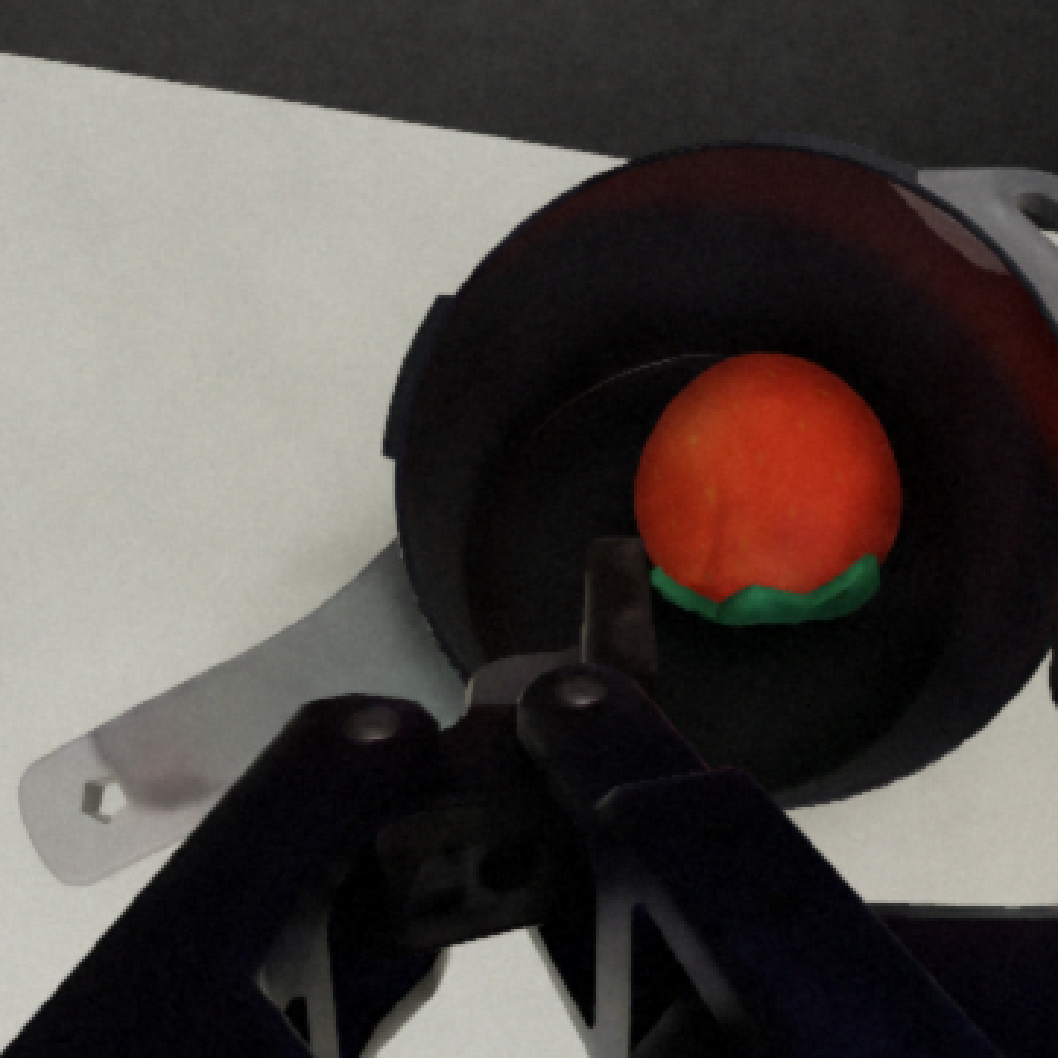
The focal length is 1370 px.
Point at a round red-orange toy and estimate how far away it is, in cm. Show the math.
Location: (767, 542)
Opposite edges: (768, 354), (768, 622)
Apparent size = 622 - 354 = 268 px
Actual size ≈ 5.2 cm
Distance = focal length · actual size / apparent size = 1370 · 5.2 / 268 = 26.6 cm
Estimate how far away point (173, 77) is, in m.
1.187
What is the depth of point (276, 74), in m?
1.189
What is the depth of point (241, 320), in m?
0.318
